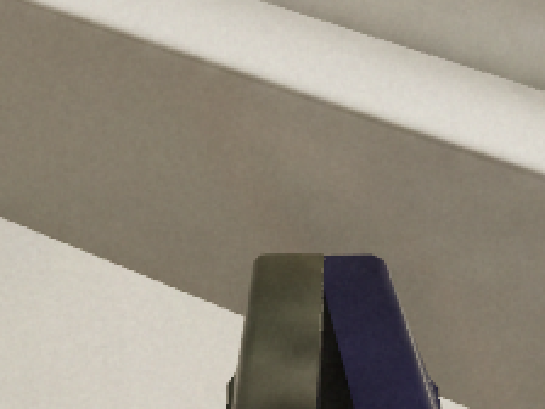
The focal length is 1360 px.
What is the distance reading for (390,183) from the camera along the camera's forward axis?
15.4cm

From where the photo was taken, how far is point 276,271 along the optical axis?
0.128 m

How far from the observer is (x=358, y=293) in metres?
0.125

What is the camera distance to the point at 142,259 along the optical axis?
19.9cm

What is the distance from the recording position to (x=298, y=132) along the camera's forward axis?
0.155 meters

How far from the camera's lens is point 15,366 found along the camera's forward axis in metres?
0.812

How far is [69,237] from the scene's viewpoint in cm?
20.5

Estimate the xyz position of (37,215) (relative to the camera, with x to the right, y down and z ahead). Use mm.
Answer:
(-35, 2, 204)

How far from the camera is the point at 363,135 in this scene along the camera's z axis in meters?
0.149

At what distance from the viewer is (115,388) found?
0.798 m

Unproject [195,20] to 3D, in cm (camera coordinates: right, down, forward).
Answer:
(-0.9, -2.1, 15.6)
